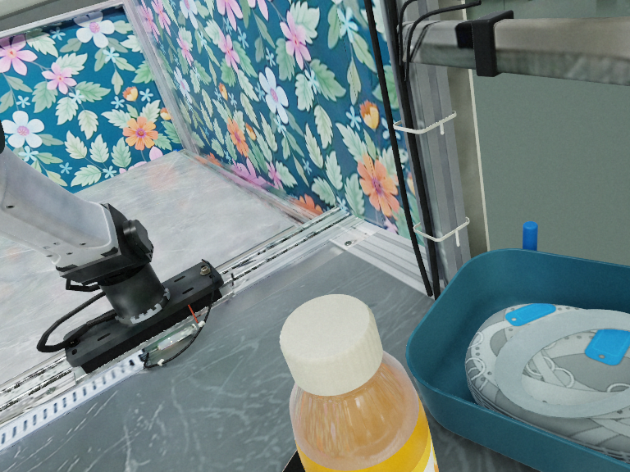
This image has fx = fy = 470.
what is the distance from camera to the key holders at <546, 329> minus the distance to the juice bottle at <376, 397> 178 mm
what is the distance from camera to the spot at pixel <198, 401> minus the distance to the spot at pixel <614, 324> 105 mm
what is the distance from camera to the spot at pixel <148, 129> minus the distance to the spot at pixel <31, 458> 828 mm
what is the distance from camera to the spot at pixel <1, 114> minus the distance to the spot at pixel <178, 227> 267 mm
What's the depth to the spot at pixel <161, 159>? 1261 mm
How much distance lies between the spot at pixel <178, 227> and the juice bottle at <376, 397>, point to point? 719 mm
